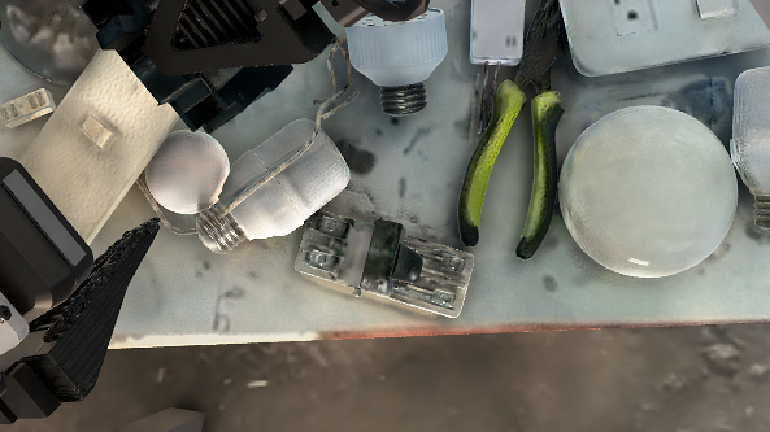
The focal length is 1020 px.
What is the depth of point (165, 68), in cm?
39.6
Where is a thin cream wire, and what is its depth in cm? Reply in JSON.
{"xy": [244, 195], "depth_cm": 52.7}
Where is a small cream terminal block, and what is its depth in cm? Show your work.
Location: (13, 109)
Edge pixels: (1, 118), (53, 97)
Span in pixels = sqrt((53 - 1)**2 + (118 - 97)**2) = 56 px
Actual span ~ 3.1 cm
Distance from the camera = focal length * actual span / span in pixels = 1020 * 3.1 / 56 = 56.5 cm
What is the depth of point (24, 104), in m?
0.585
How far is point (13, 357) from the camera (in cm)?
35.0
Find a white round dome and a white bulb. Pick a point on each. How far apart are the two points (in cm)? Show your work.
White round dome: at (635, 219), depth ~ 51.8 cm
White bulb: at (255, 212), depth ~ 53.0 cm
Offset across the image ~ 19.5 cm
Depth offset = 53.0 - 51.8 = 1.2 cm
Distance = sqrt(offset across the image**2 + depth offset**2) = sqrt(19.5**2 + 1.2**2) = 19.5 cm
